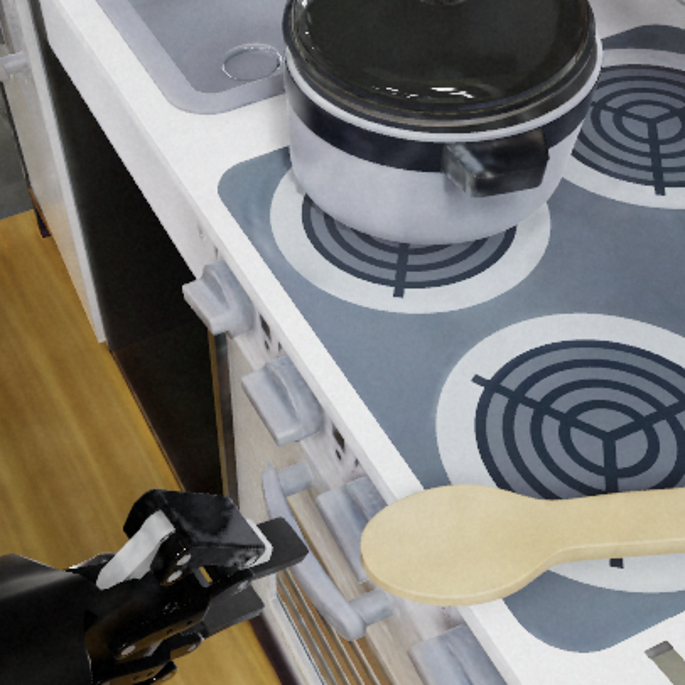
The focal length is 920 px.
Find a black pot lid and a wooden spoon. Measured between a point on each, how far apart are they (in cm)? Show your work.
Black pot lid: at (503, 7), depth ~ 34.5 cm
Wooden spoon: at (515, 540), depth ~ 28.6 cm
Difference across the image ~ 19.4 cm
Depth difference = 34.5 - 28.6 = 5.9 cm
Straight-line distance = sqrt(difference across the image**2 + depth difference**2) = sqrt(19.4**2 + 5.9**2) = 20.3 cm
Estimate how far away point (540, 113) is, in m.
0.409
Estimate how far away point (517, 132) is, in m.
0.329
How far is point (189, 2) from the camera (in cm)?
63.3
